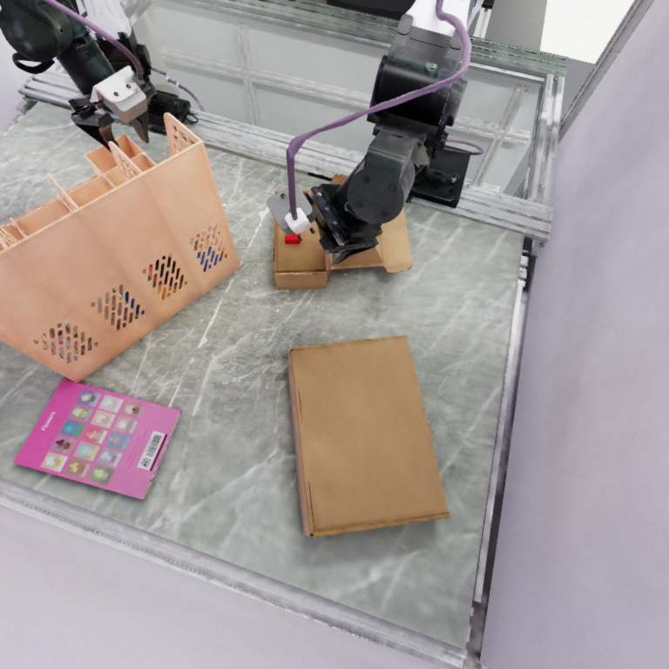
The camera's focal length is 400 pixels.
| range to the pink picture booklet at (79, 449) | 0.585 m. |
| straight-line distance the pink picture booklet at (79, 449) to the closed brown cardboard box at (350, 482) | 0.399 m. |
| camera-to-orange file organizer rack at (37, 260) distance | 0.441 m. |
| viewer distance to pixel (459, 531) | 0.571 m. |
